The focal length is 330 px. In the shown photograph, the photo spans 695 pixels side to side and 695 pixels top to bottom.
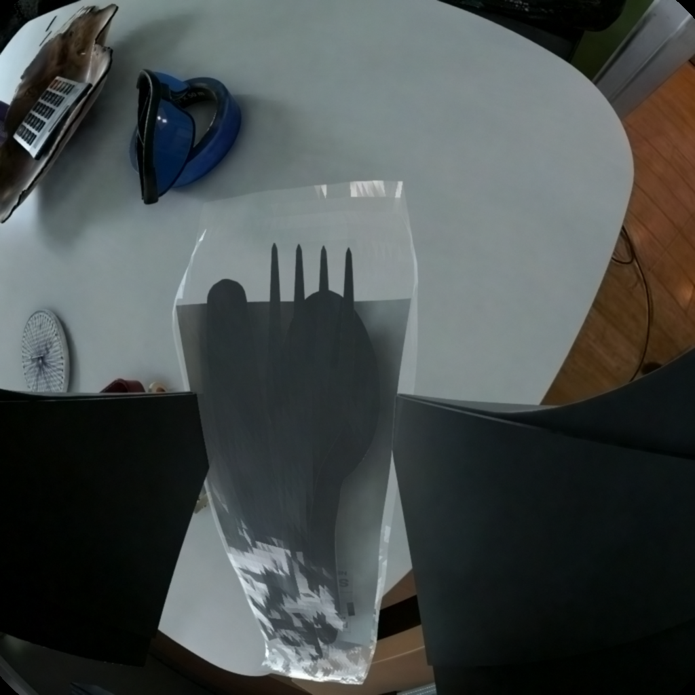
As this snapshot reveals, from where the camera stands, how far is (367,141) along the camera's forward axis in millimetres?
197

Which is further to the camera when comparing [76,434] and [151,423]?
[151,423]

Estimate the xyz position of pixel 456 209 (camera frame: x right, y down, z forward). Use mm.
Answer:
(71, -90, 193)

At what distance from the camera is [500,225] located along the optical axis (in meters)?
0.19

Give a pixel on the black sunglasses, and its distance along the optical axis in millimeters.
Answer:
[168,127], 161 millimeters

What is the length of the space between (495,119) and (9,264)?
54.7 cm

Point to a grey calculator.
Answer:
(70, 96)

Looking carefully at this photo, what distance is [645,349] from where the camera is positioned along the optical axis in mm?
821

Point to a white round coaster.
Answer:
[45,326]

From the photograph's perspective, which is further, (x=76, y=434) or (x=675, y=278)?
(x=675, y=278)

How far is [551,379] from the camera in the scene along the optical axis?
192 mm

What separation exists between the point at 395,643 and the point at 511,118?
46.0 cm

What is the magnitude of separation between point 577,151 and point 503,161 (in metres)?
0.07

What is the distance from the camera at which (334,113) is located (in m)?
0.20

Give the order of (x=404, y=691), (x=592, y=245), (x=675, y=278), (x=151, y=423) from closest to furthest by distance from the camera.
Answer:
(x=151, y=423)
(x=592, y=245)
(x=404, y=691)
(x=675, y=278)

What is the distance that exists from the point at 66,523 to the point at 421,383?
0.19 meters

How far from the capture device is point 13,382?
258 millimetres

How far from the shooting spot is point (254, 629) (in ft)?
0.77

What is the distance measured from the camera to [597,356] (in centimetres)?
85.6

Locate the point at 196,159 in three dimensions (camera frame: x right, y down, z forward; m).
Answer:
(-0.106, -0.132, 0.189)

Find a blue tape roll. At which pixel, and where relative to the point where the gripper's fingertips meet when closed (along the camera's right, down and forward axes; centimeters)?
[211, 154], offset (-8.4, -15.6, 10.0)
